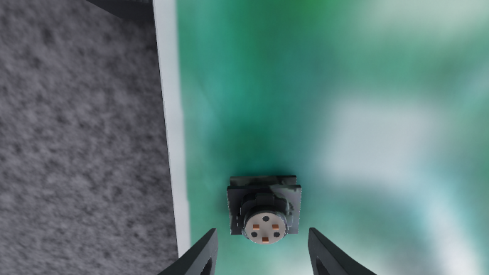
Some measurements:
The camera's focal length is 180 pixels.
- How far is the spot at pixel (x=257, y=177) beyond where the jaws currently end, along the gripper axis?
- I'd say 0.041 metres.
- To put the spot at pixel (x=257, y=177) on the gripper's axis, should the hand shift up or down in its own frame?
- It's up.
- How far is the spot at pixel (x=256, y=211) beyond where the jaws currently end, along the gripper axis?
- I'd say 0.010 metres.
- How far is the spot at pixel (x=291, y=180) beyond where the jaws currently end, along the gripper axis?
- I'd say 0.040 metres.
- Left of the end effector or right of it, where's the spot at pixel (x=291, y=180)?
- Confirmed: right.
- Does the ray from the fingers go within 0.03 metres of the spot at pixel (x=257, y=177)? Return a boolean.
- True
